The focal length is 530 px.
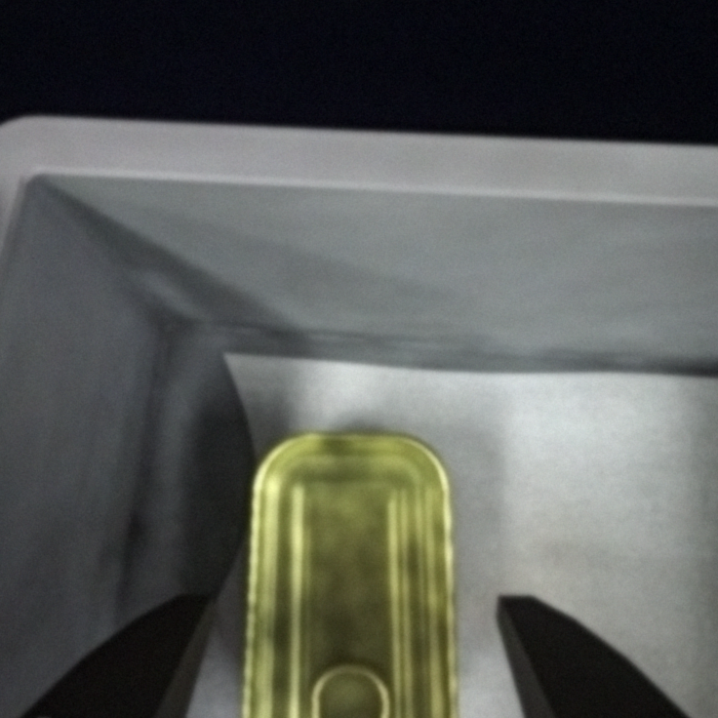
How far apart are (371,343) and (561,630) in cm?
12.1

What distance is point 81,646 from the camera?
0.162 metres

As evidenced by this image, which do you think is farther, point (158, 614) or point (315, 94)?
point (315, 94)

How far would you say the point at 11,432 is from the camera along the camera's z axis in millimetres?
117

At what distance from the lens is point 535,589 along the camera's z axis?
19.1 cm

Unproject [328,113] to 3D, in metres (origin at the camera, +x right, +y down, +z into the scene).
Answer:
(-0.014, -0.112, 0.244)

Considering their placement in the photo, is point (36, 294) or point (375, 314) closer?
point (36, 294)

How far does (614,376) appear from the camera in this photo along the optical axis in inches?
8.26

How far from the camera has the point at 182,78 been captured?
9.82 inches

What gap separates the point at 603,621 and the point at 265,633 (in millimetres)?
122

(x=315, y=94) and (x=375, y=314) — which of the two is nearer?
(x=375, y=314)

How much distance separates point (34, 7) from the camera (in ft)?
0.845

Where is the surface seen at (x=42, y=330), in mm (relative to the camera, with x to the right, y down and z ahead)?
(-75, -7, 126)

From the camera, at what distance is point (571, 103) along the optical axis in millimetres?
248

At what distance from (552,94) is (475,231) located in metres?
0.166

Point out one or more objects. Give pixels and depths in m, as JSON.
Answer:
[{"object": "gold rectangular can", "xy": [344, 618], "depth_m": 0.143}]

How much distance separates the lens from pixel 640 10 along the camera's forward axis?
0.261 metres

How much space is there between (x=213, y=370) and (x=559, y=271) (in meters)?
0.133
